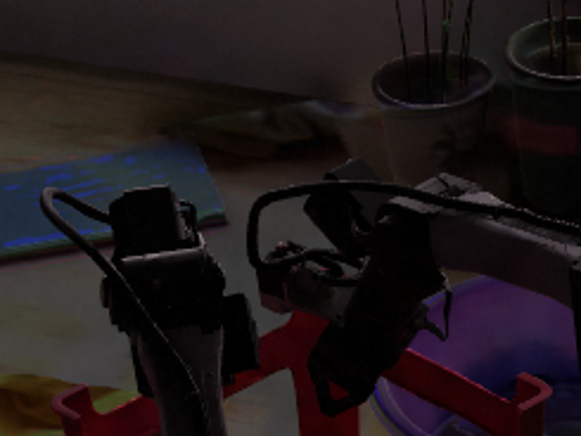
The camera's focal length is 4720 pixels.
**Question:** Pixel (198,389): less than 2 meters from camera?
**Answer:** No.

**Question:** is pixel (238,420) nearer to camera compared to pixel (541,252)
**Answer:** No.

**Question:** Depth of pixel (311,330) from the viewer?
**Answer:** About 4.34 meters.

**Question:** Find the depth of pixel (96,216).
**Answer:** About 3.79 meters.

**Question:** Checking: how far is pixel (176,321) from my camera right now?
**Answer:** About 3.60 meters.

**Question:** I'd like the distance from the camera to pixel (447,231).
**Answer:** About 3.98 meters.

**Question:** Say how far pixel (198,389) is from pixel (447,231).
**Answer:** About 0.45 meters.

